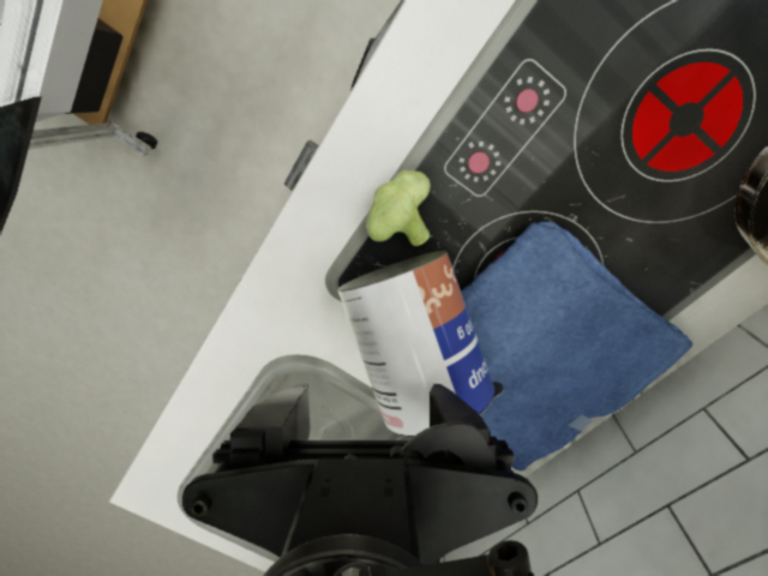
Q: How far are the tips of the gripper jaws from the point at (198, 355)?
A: 0.176 m.
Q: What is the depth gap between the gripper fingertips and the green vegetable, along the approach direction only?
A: 0.031 m.
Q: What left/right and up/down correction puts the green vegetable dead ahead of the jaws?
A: Right: 0.011 m / up: 0.092 m.
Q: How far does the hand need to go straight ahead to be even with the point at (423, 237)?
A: 0.051 m.
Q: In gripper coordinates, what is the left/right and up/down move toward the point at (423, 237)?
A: Right: 0.029 m / up: 0.081 m.
